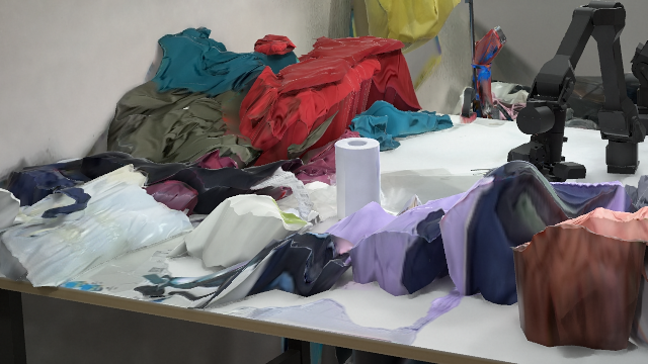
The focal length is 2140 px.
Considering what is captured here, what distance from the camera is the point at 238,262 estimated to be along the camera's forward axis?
4180mm

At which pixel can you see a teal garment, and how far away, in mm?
(390, 118), 5066 mm

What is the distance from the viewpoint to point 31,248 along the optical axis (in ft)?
13.827

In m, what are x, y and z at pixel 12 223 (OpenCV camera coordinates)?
(-0.624, 0.084, 4.295)

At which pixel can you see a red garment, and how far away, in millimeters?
(326, 62), 5034 millimeters

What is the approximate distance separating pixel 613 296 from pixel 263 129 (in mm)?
1329

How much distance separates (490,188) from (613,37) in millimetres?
769

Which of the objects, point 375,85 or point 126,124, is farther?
point 375,85

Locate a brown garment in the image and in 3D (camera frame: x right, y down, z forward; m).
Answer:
(593, 277), at (0.460, 0.163, 3.653)

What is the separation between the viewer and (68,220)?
4.316m

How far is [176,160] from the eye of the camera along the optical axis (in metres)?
4.731

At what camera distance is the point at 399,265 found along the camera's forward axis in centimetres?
398.9

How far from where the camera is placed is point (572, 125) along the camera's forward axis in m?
6.244

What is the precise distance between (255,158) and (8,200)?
0.684m

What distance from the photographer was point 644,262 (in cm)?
370.8

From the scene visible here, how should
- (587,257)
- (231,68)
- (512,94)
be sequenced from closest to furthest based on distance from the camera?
(587,257) → (231,68) → (512,94)

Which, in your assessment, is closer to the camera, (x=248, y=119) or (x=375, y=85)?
(x=248, y=119)

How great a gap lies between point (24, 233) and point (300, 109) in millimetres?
820

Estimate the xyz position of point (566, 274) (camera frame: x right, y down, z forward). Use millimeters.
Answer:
(414, 158, 3665)

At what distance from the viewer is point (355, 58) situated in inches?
199.87
